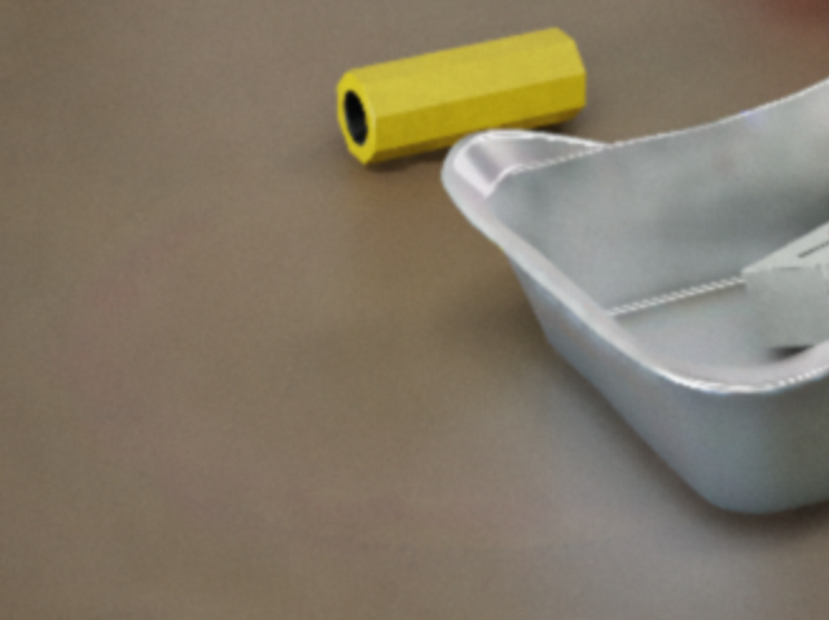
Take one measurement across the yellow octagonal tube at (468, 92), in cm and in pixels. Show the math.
True span ≈ 7.4 cm
Opposite edges: (340, 121), (584, 68)
Span in pixels = √((584 − 340)² + (121 − 68)²) = 250 px
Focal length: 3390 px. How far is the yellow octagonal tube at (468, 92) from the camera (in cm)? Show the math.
Distance from the camera = focal length × true span / span in pixels = 3390 × 7.4 / 250 = 100.3 cm
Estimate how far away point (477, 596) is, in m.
0.798
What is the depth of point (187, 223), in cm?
96.2
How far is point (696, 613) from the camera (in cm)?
79.4
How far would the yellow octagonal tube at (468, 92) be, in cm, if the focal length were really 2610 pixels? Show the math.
Distance from the camera = focal length × true span / span in pixels = 2610 × 7.4 / 250 = 77.3 cm
